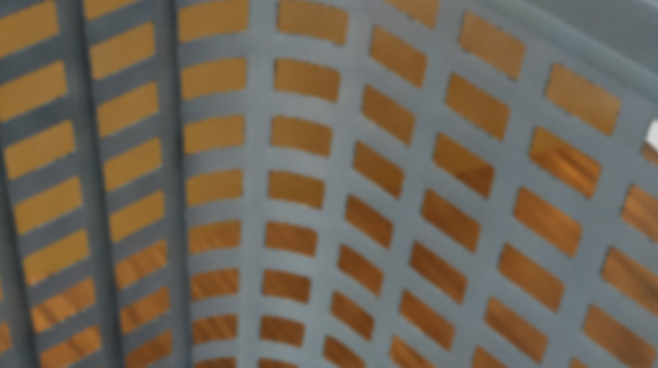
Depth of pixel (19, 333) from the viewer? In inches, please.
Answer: 18.2 inches
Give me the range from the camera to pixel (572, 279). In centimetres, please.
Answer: 41.9 centimetres
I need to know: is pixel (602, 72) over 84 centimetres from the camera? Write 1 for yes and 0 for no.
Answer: 0
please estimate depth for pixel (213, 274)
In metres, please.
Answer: 0.666 metres
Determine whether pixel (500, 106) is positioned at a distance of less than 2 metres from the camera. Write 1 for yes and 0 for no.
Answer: 1
